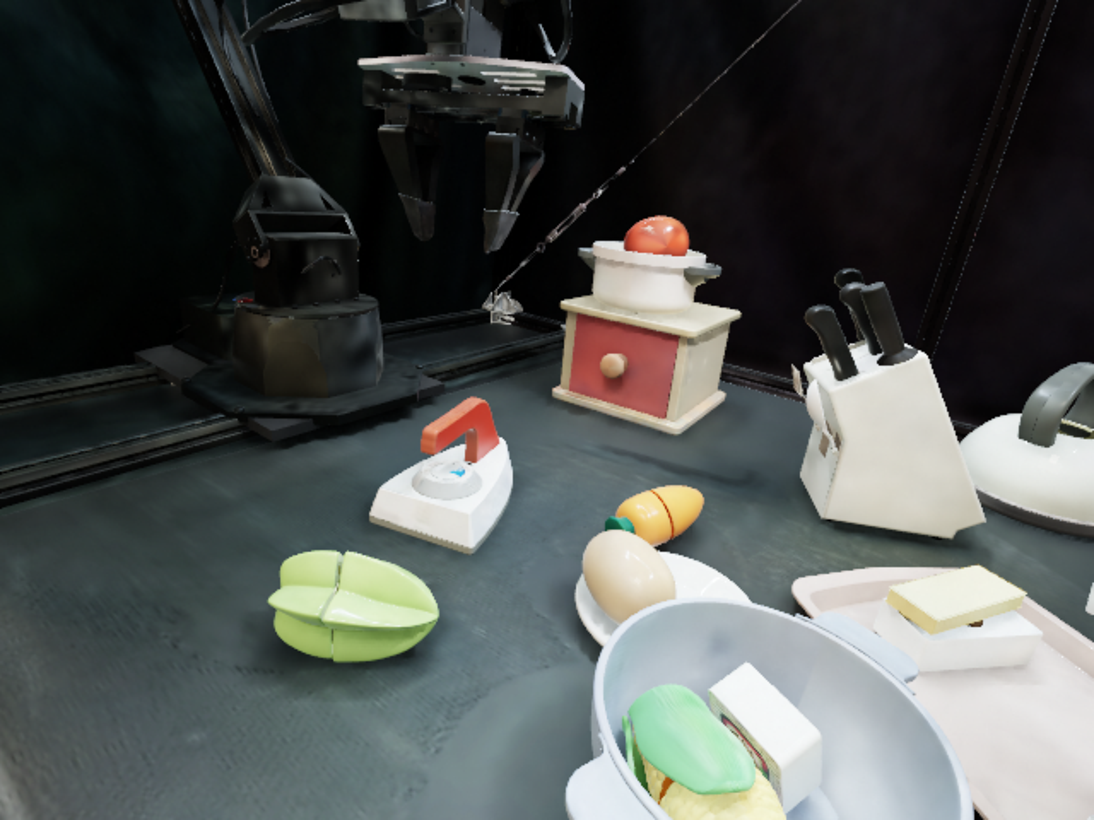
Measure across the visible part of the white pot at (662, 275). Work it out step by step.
Physical size ≈ 5.5 cm
Edges: (643, 312), (650, 254)
Apparent size = sqrt((650 - 643)^2 + (312 - 254)^2) = 58 px
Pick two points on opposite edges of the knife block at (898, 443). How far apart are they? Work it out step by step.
Physical size ≈ 11.8 cm
Edges: (802, 478), (951, 425)
Apparent size = sqrt((951 - 802)^2 + (478 - 425)^2) = 158 px
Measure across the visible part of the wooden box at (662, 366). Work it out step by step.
Physical size ≈ 18.0 cm
Edges: (562, 357), (720, 372)
Apparent size = sqrt((720 - 562)^2 + (372 - 357)^2) = 159 px
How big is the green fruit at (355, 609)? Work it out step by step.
Physical size ≈ 7.3 cm
Edges: (278, 589), (430, 630)
Apparent size = sqrt((430 - 278)^2 + (630 - 589)^2) = 157 px
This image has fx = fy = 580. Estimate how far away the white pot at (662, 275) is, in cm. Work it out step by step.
Depth = focal length * physical size / apparent size = 580 * 5.5 / 58 = 55.0 cm
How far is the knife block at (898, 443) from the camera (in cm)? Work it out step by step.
Depth = focal length * physical size / apparent size = 580 * 11.8 / 158 = 43.3 cm
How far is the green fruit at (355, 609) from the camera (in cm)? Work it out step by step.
Depth = focal length * physical size / apparent size = 580 * 7.3 / 157 = 27.0 cm
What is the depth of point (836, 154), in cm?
64.1
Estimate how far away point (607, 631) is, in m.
0.295
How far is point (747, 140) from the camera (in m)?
0.691
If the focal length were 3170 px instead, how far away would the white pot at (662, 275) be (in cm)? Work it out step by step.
Depth = focal length * physical size / apparent size = 3170 * 5.5 / 58 = 300.6 cm
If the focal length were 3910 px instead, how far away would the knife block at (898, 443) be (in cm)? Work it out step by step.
Depth = focal length * physical size / apparent size = 3910 * 11.8 / 158 = 292.0 cm
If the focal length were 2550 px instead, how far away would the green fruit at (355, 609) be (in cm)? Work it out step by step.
Depth = focal length * physical size / apparent size = 2550 * 7.3 / 157 = 118.6 cm
